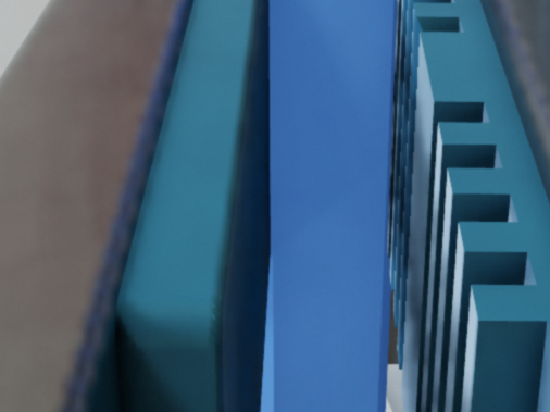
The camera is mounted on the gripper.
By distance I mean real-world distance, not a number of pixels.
I want to know how far pixel 5,150 is from pixel 190,375. Answer in a sentence.
Answer: My estimate is 12 millimetres.
Estimate the distance that separates pixel 301,8 and pixel 328,219. Tell me briefly.
Answer: ~14 millimetres
Is it the case that pixel 190,375 lies farther from the camera than pixel 301,8? (Y/N)
Answer: N
